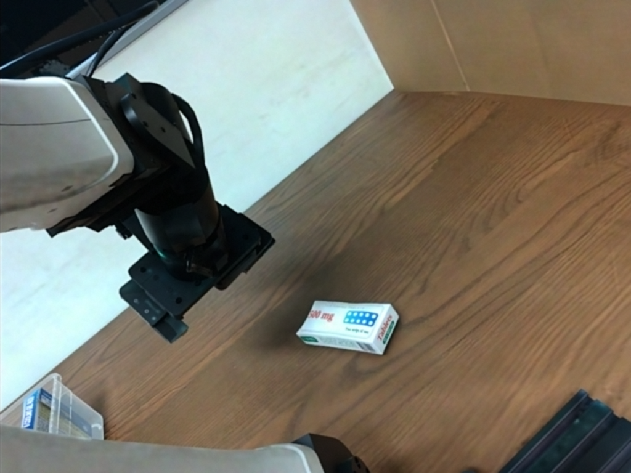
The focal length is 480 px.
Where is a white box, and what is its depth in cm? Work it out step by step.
Location: (353, 330)
Endpoints: (344, 348), (350, 303)
Size in the image = sqrt((350 - 344)^2 + (348 - 303)^2) = 45 px
Real size ≈ 5.1 cm
Distance from the camera = focal length * real size / size in the image = 480 * 5.1 / 45 = 54.4 cm
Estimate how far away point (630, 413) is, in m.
0.353
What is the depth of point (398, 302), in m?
0.565
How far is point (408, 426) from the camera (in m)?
0.441
